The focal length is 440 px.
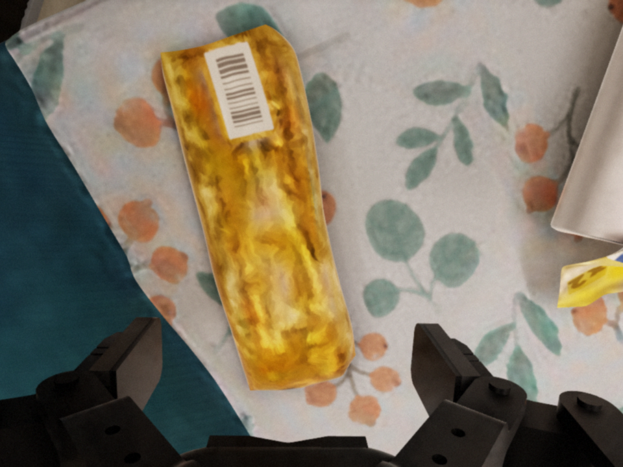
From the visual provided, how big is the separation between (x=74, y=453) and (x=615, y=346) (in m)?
0.299

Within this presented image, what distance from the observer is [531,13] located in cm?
22.7

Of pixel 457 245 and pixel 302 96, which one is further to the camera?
pixel 457 245

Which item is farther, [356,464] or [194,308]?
[194,308]

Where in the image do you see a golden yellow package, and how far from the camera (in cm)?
[267, 182], 21.1 cm

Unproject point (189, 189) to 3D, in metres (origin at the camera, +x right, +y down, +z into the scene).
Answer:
(-0.066, -0.024, 0.238)

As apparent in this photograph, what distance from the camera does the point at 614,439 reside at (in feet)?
0.286

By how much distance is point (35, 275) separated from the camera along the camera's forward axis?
245 millimetres

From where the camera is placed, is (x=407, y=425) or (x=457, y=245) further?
(x=407, y=425)

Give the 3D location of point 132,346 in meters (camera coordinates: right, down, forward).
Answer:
(-0.049, 0.031, 0.120)

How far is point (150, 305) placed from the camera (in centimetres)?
25.1

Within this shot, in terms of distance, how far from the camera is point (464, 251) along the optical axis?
0.251 metres

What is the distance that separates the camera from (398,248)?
24.9cm

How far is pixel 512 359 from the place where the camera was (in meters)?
0.266

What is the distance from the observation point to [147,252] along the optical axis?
0.244 m

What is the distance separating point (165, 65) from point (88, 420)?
172 millimetres

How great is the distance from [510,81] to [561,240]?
3.76 inches

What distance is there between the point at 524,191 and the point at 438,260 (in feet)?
0.200
